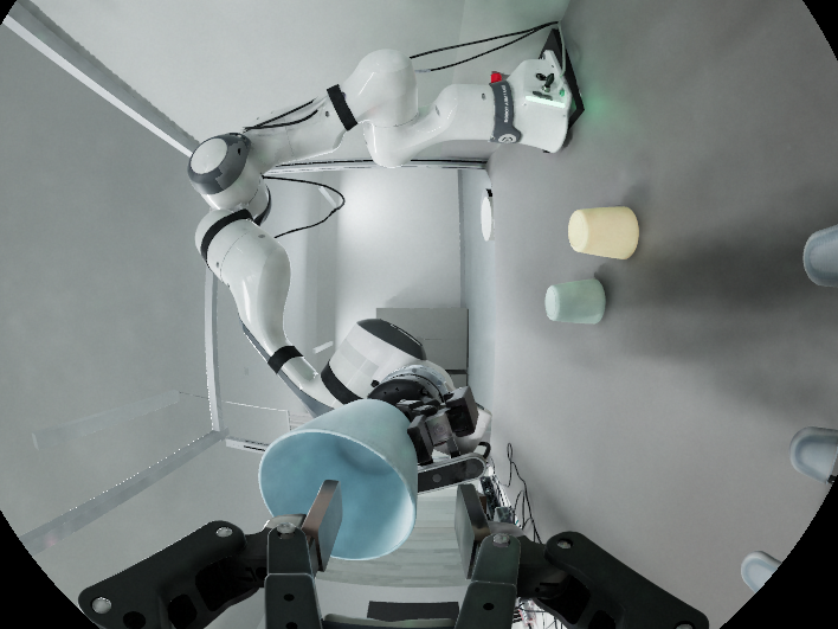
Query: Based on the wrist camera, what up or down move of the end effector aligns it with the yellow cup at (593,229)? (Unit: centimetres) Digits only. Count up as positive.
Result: 17.2
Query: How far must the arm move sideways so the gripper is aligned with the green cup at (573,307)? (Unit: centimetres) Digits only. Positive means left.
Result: -25.6
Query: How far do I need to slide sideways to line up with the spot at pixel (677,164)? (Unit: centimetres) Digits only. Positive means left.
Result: -31.1
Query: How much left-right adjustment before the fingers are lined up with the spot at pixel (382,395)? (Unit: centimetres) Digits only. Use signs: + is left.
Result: 1.9
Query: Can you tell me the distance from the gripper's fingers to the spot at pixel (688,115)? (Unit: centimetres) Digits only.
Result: 42.5
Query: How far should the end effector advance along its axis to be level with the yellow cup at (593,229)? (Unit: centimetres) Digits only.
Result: 23.9
